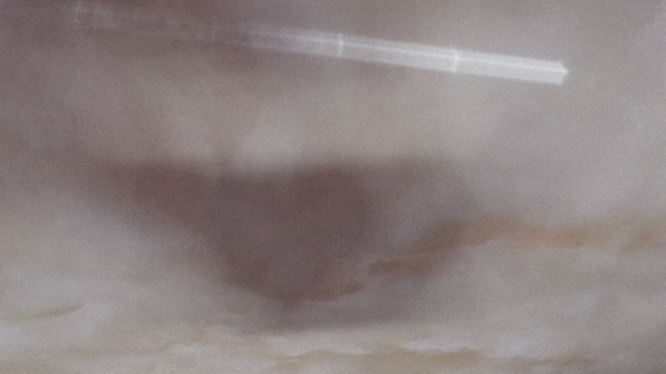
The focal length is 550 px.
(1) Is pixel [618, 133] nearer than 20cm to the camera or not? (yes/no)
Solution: Yes
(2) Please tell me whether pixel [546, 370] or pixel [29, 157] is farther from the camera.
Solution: pixel [546, 370]
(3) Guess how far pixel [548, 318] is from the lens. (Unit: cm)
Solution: 13.1
